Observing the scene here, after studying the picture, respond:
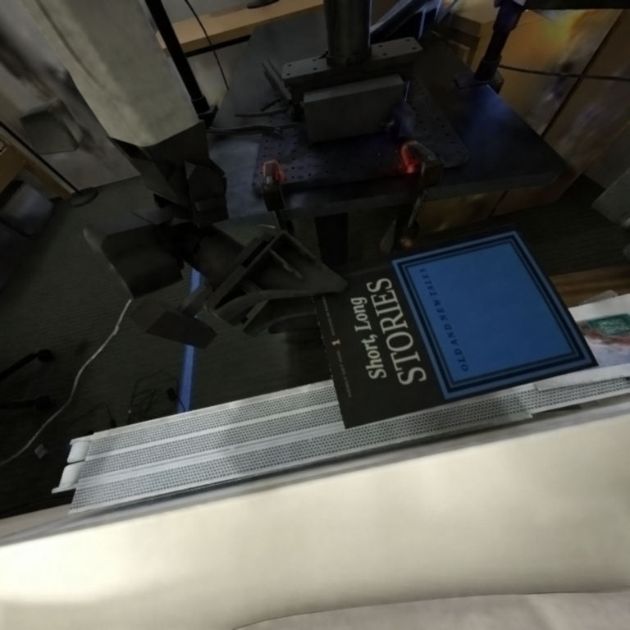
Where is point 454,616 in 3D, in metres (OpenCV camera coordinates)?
(0.066, 0.142, 0.102)

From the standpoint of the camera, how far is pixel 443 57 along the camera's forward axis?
48.0cm

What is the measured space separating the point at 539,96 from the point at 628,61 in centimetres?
27.8

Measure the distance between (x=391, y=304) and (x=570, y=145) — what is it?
1.454 m

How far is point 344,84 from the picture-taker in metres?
0.324

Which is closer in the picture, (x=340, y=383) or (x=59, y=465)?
(x=340, y=383)

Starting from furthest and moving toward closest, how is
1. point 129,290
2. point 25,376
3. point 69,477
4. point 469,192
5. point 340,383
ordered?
1. point 25,376
2. point 69,477
3. point 469,192
4. point 129,290
5. point 340,383

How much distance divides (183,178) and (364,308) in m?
0.199

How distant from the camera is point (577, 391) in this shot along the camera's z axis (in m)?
0.329

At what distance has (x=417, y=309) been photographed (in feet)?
0.646

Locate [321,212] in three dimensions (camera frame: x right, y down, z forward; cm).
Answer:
(1.0, -14.8, 31.5)

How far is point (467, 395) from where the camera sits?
17.6 cm

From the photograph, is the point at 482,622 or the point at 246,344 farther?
the point at 246,344

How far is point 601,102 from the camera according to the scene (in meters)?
0.810

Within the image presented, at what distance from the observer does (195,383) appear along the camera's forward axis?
3.264ft

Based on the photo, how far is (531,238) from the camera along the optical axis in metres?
1.113

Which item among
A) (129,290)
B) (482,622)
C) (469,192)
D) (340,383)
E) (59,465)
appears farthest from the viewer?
(59,465)

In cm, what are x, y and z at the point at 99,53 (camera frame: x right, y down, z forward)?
(-13.0, -15.8, 13.1)

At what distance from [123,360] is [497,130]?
1.561 meters

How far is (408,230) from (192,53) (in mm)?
1870

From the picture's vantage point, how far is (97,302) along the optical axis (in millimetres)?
1328

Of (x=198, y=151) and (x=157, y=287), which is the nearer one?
(x=198, y=151)

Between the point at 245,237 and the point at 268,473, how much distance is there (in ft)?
4.503
